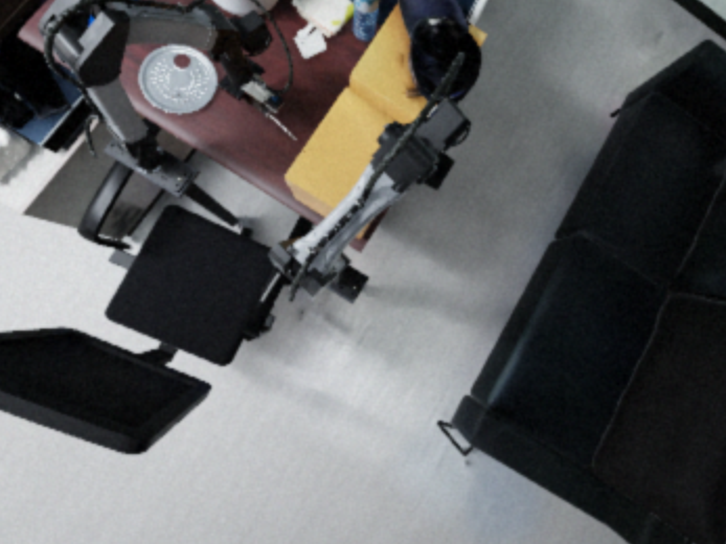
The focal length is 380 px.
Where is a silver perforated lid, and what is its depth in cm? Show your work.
Position in the image: (153, 68)
Edges: (151, 52), (204, 105)
Size in the image = √((204 - 151)² + (105 - 52)²) = 75 px
Physical size ≈ 18.8 cm
Distance from the camera = focal length × physical size / size in the image = 380 × 18.8 / 75 = 95.3 cm
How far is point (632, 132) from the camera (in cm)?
164.3
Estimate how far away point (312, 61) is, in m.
1.067
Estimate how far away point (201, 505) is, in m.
1.568
